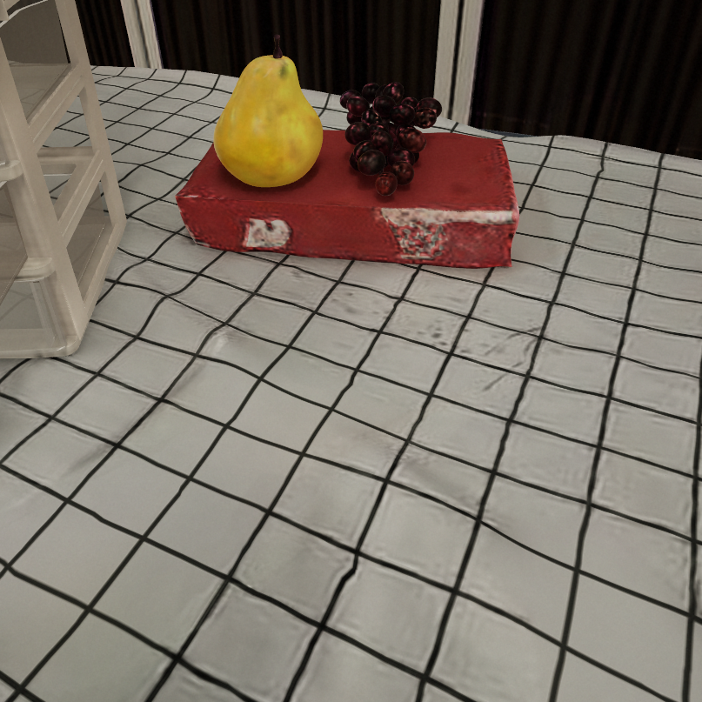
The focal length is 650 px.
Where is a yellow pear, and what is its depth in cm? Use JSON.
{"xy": [257, 123], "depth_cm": 42.7}
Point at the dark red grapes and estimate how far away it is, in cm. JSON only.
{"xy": [366, 130], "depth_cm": 47.8}
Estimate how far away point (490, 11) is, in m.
0.83
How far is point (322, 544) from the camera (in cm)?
31.0
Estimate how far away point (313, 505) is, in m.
0.33
